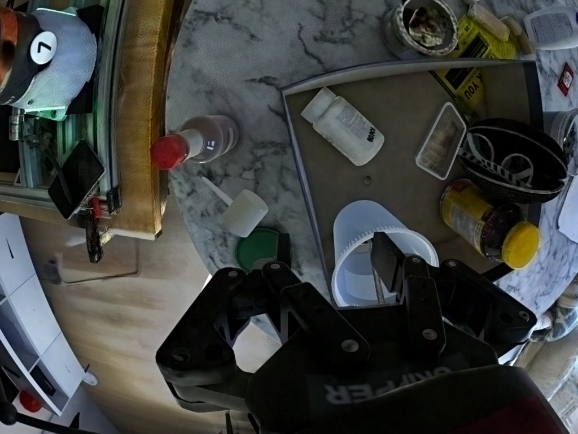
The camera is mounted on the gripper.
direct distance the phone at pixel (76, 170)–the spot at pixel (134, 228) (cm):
14.6
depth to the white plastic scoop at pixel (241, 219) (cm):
34.3
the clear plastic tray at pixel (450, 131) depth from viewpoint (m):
0.334
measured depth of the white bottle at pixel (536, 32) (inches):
9.4
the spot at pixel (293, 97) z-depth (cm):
32.7
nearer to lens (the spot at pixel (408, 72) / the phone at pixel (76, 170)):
spot at pixel (408, 72)
